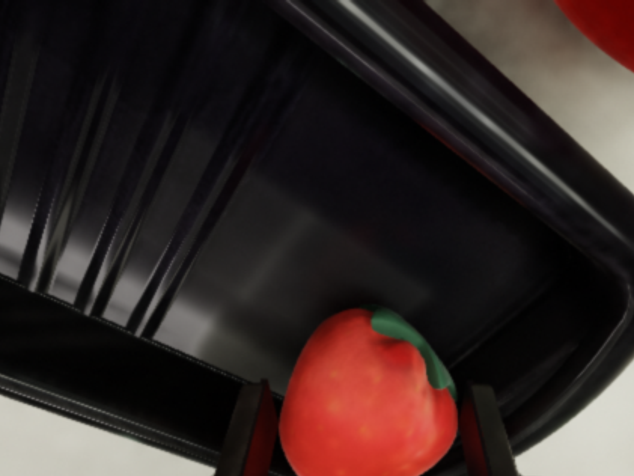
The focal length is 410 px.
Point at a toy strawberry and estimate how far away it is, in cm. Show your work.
Pixel: (353, 437)
Endpoints: (286, 455), (435, 355)
Apparent size = √((435 - 286)² + (455 - 355)²) = 179 px
Real size ≈ 4.8 cm
Depth = focal length · real size / apparent size = 410 · 4.8 / 179 = 11.0 cm
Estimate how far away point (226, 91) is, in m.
0.100
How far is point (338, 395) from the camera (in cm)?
10.2
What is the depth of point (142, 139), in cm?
10.7
